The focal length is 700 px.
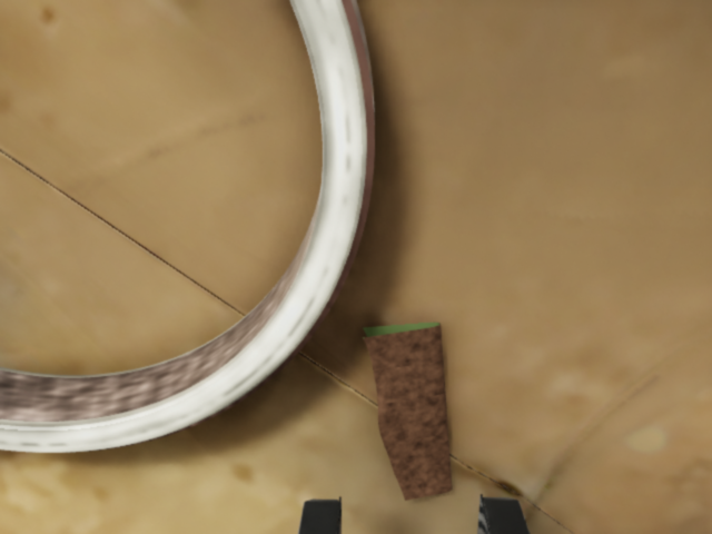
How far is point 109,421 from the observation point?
17.2cm

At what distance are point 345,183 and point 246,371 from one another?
0.052 m

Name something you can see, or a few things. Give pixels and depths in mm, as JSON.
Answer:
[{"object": "brown sandpaper strip", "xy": [411, 423], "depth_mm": 193}, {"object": "large round ring", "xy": [335, 225], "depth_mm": 145}]

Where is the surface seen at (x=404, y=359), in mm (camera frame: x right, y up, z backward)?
(13, -24, -183)

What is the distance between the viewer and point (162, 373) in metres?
0.183

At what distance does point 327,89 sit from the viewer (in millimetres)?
132

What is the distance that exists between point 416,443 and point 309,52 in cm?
11.4

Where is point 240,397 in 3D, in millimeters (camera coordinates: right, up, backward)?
(-28, -32, -170)

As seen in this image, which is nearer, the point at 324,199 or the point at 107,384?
the point at 324,199

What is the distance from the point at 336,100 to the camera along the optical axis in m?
0.133

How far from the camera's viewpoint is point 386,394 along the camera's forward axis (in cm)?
18.8

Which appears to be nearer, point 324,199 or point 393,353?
point 324,199

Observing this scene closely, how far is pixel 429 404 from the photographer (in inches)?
7.51

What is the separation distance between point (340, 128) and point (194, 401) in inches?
2.99

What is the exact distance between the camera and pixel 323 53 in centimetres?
12.9

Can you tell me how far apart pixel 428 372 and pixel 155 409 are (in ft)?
0.230

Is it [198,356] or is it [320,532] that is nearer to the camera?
[320,532]

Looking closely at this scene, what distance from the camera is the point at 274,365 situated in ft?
0.532
